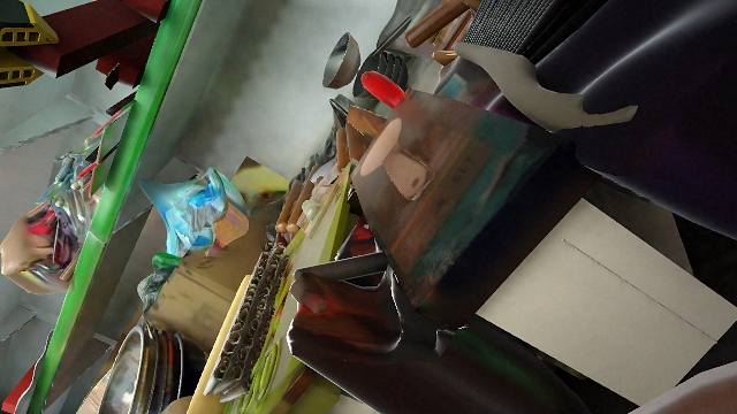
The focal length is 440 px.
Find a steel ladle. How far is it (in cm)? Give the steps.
Location: (349, 63)
Edge pixels: (331, 88), (355, 40)
Apparent size = sqrt((355 - 331)^2 + (88 - 40)^2) = 54 px
Real size: about 8.0 cm
Depth = focal length * real size / apparent size = 440 * 8.0 / 54 = 65.2 cm
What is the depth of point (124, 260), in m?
1.254
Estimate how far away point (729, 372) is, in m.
0.067
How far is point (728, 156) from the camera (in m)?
0.187
